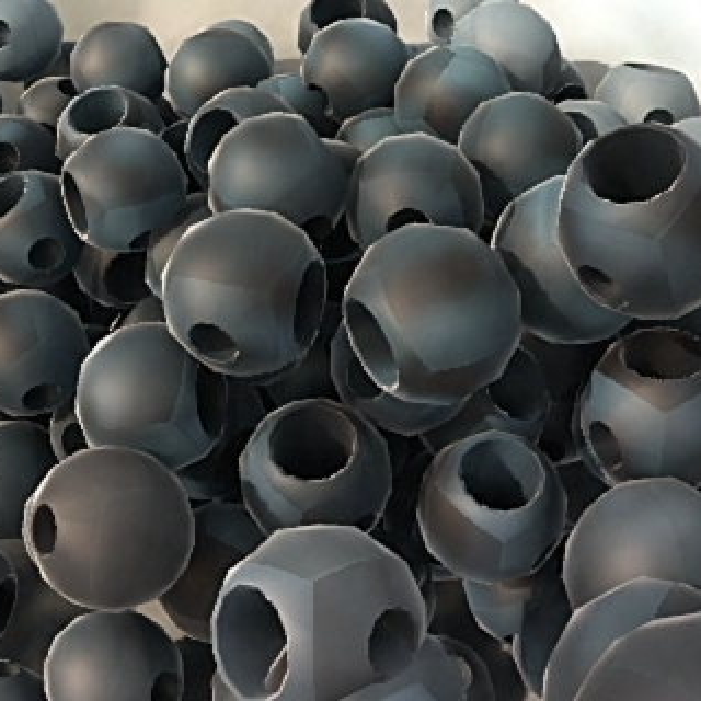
Checking: how far is pixel [320, 55] from my camera right now?
=> approximately 123 mm
How far into the scene is pixel [358, 283], counting from the camera?
=> approximately 81 mm
For this image, determine the depth of the bead at [79, 529].
=> approximately 78 mm
Where along the depth axis is the dark grey beads at [259, 355], counting from the camera?
=> approximately 85 mm
